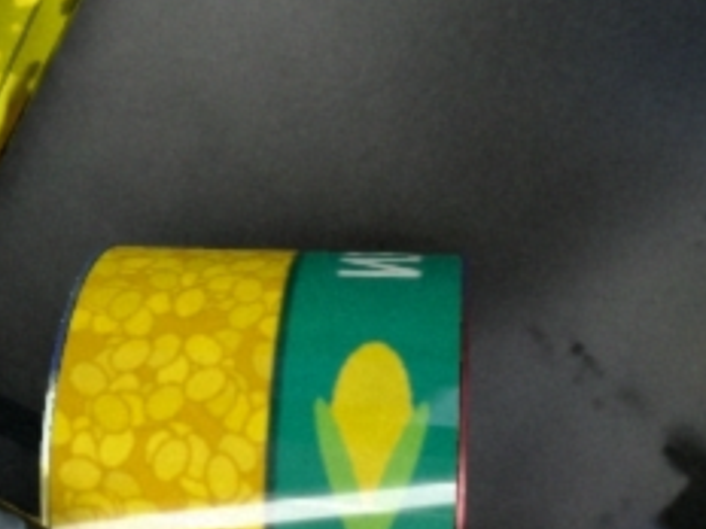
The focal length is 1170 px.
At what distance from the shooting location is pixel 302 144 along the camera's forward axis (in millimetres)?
196

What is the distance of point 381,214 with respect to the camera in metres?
0.199

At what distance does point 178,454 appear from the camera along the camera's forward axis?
5.89 inches

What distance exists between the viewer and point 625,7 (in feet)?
0.605

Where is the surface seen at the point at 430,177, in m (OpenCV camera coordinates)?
(0.013, -0.014, 0.196)

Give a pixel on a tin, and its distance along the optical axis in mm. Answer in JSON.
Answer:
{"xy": [232, 515], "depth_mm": 149}

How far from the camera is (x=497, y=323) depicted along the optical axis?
0.672 feet

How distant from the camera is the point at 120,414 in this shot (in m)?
0.151

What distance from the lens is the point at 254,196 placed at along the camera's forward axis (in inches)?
7.87

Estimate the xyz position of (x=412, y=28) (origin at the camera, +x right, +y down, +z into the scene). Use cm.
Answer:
(0.9, -3.7, 18.8)

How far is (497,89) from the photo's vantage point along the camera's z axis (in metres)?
0.190
